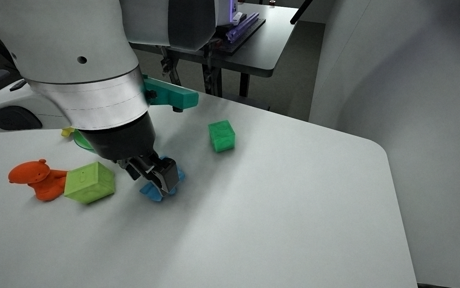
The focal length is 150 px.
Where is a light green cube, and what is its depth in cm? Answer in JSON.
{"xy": [91, 184], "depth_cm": 27.6}
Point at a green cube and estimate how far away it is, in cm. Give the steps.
Location: (223, 141)
Edge pixels: (218, 122), (226, 149)
Size in the image = sqrt((226 - 218)^2 + (149 - 122)^2) = 28 px
Physical size: about 7.4 cm
Distance from the camera = focal length * physical size / size in the image = 150 * 7.4 / 28 = 39.6 cm
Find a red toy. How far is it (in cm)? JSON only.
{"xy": [54, 183], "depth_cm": 30.7}
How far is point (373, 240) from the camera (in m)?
0.273
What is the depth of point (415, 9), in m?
0.487
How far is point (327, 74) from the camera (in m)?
1.441
